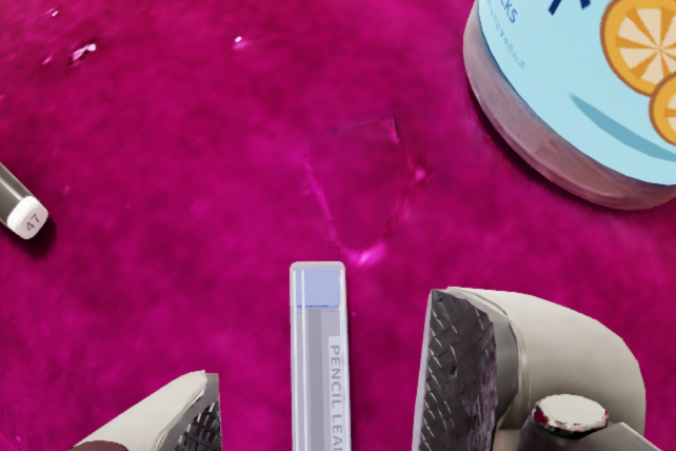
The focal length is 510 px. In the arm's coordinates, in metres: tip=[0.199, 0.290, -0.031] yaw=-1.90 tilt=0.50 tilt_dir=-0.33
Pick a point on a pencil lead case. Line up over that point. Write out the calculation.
Pencil lead case: pixel (315, 435)
Going straight down, the gripper lands at: (315, 402)
Error right in the image ≈ 0.000 m
Error up in the image ≈ -0.009 m
Image right, in the arm's axes = (cos(yaw), sin(yaw)) = (cos(-1.90), sin(-1.90)) = (-0.323, -0.946)
Image up, in the arm's axes = (-sin(yaw), cos(yaw)) = (0.946, -0.323)
Move = error right × image right + error up × image up = 0.000 × (-0.323, -0.946) + (-0.009) × (0.946, -0.323) = (-0.009, 0.003) m
New position = tip + move = (0.199, 0.290) + (-0.009, 0.003) = (0.190, 0.293) m
Length of the move = √((-0.009)² + 0.003²) = 0.009 m
Already lined up (within 0.02 m)? 0.009 < 0.02, so yes
